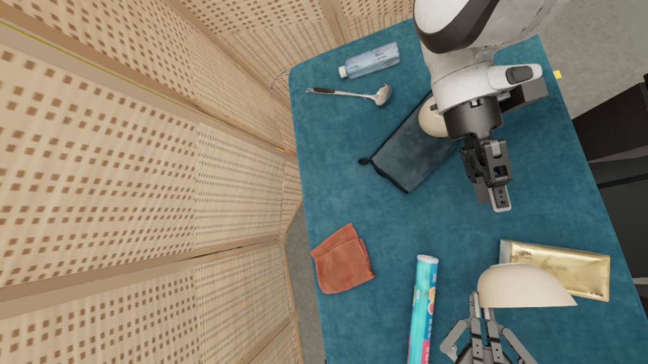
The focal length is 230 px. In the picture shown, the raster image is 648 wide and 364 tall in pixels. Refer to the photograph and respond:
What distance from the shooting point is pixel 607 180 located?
85.9cm

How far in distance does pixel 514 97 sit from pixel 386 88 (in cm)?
40.0

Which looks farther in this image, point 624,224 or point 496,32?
point 624,224

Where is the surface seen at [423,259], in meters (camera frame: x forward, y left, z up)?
(0.570, -0.248, -0.194)

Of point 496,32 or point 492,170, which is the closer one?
point 496,32

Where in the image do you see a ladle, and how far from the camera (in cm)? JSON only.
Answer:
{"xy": [386, 89], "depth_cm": 68.9}

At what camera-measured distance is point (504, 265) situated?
0.361 metres

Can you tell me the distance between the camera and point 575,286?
45.4 cm

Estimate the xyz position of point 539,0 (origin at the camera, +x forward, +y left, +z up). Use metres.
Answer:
(0.241, -0.228, 0.192)

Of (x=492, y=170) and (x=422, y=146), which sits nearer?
(x=492, y=170)

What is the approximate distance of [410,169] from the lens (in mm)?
638

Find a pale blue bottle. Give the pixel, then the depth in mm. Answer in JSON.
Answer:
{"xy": [375, 58], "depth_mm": 673}

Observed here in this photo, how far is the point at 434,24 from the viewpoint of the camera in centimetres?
25.0

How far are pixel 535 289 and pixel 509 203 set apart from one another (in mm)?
119

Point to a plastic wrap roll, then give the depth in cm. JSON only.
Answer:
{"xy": [418, 344], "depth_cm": 55.0}

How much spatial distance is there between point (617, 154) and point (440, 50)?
72.1 centimetres

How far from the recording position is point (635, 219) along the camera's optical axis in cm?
82.1

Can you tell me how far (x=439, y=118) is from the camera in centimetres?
57.7

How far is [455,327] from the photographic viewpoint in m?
0.361

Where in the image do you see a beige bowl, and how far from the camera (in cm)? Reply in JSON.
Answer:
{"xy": [512, 292], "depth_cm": 32.2}

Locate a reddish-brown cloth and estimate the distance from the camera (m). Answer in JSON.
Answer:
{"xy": [337, 265], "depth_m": 0.669}

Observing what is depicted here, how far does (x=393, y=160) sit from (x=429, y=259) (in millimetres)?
278
